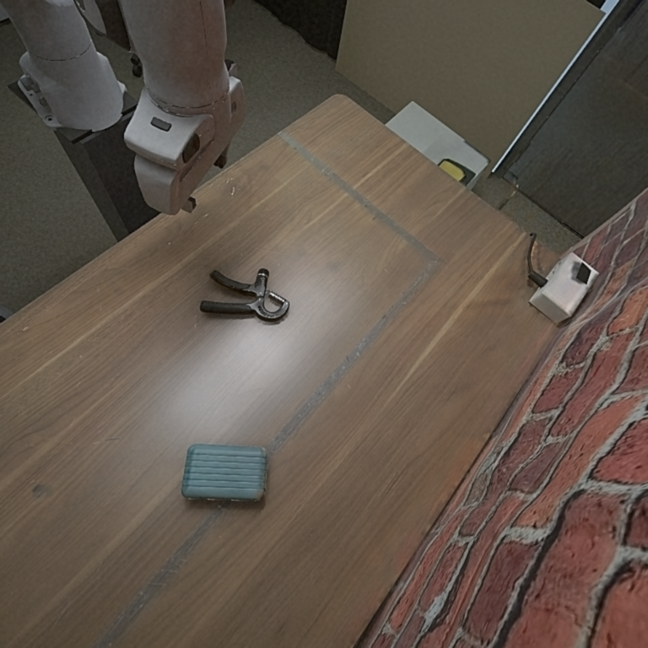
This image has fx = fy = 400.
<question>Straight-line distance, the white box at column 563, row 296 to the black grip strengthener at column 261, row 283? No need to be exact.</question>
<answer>0.59 m</answer>
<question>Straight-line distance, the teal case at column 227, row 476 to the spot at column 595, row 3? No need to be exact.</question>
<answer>1.96 m</answer>
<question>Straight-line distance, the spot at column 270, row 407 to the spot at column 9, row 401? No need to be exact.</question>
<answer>0.40 m</answer>
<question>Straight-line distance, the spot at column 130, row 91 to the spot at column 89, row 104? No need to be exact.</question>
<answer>1.54 m</answer>
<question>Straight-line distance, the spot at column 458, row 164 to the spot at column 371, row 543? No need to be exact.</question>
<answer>1.58 m</answer>
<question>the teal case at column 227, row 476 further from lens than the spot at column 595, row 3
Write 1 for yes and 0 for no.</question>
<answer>0</answer>
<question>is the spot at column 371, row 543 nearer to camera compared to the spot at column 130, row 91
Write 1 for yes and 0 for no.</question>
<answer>1</answer>
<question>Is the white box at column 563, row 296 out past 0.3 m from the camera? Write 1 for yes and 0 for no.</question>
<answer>1</answer>
